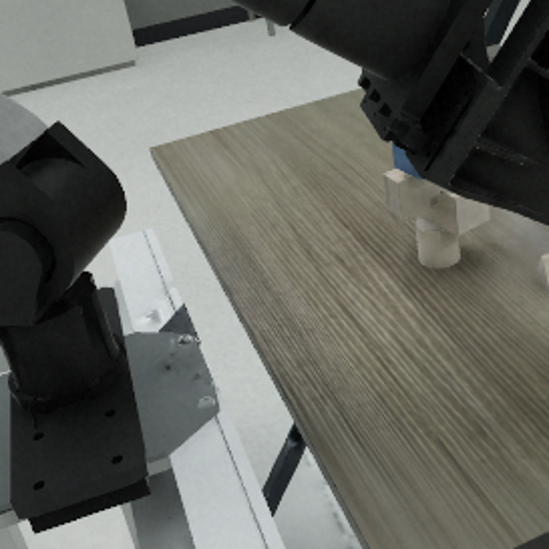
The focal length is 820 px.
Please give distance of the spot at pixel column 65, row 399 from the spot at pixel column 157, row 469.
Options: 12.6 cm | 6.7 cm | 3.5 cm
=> 6.7 cm
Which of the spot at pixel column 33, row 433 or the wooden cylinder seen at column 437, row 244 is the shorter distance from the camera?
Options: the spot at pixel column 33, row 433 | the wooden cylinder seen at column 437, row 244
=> the spot at pixel column 33, row 433
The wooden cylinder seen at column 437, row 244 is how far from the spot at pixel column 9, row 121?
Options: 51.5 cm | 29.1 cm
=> 29.1 cm
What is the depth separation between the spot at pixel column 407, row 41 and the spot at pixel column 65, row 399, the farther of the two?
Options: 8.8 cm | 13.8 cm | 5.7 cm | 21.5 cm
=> 13.8 cm
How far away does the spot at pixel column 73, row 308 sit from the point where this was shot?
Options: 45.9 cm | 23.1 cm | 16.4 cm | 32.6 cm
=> 45.9 cm
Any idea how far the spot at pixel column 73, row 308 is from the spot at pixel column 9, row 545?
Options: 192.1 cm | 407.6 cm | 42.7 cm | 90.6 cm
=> 42.7 cm
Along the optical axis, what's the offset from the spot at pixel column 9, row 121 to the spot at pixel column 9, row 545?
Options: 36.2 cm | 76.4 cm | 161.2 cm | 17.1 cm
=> 36.2 cm
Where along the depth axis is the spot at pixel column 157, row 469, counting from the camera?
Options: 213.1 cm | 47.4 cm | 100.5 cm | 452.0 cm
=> 47.4 cm
